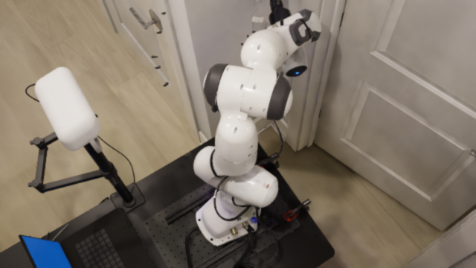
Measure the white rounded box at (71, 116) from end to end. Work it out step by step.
Real span ≈ 19.0 cm
Endpoints: (47, 73), (86, 144)
Span in the image = √((86 - 47)² + (144 - 73)²) = 81 px
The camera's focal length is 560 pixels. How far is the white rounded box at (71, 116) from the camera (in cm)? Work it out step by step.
Depth = focal length × real span / span in the image = 560 × 19.0 / 81 = 131.4 cm
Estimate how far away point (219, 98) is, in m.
1.331
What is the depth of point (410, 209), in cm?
273.8
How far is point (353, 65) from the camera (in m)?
2.080
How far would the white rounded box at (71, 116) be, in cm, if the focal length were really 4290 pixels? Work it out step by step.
Depth = focal length × real span / span in the image = 4290 × 19.0 / 81 = 1006.3 cm
